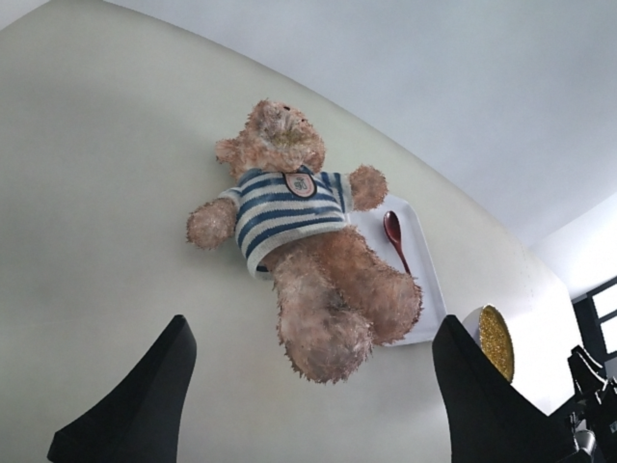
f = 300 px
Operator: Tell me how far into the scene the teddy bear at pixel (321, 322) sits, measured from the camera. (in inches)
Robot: That's 6.9 inches.
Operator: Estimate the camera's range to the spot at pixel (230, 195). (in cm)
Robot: About 25.8 centimeters from the camera.
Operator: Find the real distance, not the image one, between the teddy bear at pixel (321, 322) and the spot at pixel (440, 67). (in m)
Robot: Straight line: 0.586 meters.
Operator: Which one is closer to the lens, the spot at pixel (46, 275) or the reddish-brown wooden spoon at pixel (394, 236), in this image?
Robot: Should be the spot at pixel (46, 275).
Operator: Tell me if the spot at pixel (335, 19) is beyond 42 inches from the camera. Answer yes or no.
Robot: No
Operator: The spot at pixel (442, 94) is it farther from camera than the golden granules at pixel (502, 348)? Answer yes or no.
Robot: Yes
